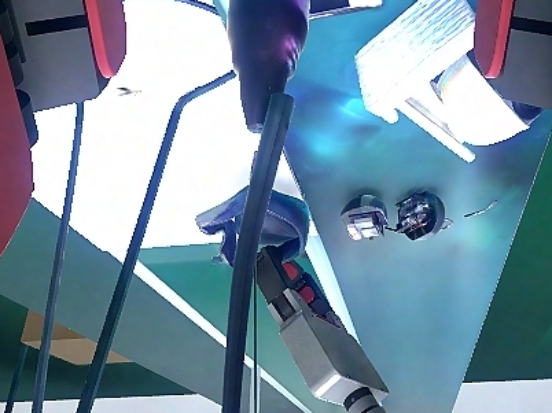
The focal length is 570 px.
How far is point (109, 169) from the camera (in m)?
0.924
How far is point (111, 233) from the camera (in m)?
1.139
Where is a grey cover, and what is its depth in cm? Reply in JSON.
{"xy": [434, 213], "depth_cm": 99.7}
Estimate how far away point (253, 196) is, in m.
0.229
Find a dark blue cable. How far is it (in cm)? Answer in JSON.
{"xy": [87, 399], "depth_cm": 26.0}
